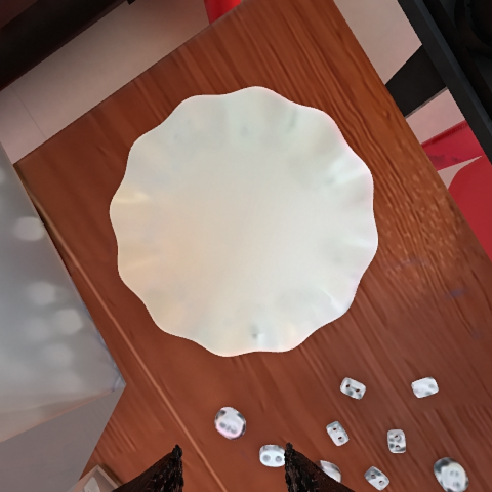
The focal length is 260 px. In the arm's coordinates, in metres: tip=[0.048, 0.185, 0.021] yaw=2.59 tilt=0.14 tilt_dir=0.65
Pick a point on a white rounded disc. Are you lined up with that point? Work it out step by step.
White rounded disc: pixel (229, 423)
Where the gripper would land: (243, 349)
Gap right in the picture ~ -0.012 m
Gap up in the picture ~ -0.061 m
Picture right, in the arm's axes = (cos(yaw), sin(yaw)) = (cos(2.59), sin(2.59)) = (-0.852, 0.524)
Picture up, in the arm's axes = (-sin(yaw), cos(yaw)) = (-0.524, -0.852)
Move = gap right * picture right + gap up * picture up = -0.012 * (-0.852, 0.524) + (-0.061) * (-0.524, -0.852) = (0.042, 0.046) m
Target = tip + move = (0.048, 0.185) + (0.042, 0.046) = (0.090, 0.231) m
Distance to move = sqrt(0.042**2 + 0.046**2) = 0.062 m
Lined up (within 0.02 m)? 0.062 >= 0.02, so no
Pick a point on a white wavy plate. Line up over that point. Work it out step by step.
White wavy plate: pixel (256, 271)
Where the gripper would land: (243, 349)
Gap right in the picture ~ 0.011 m
Gap up in the picture ~ 0.068 m
Picture right, in the arm's axes = (cos(yaw), sin(yaw)) = (cos(2.59), sin(2.59)) = (-0.852, 0.524)
Picture up, in the arm's axes = (-sin(yaw), cos(yaw)) = (-0.524, -0.852)
Move = gap right * picture right + gap up * picture up = 0.011 * (-0.852, 0.524) + 0.068 * (-0.524, -0.852) = (-0.045, -0.052) m
Target = tip + move = (0.048, 0.185) + (-0.045, -0.052) = (0.003, 0.133) m
Distance to move = sqrt((-0.045)**2 + (-0.052)**2) = 0.069 m
Already lined up (within 0.02 m)? 0.069 >= 0.02, so no
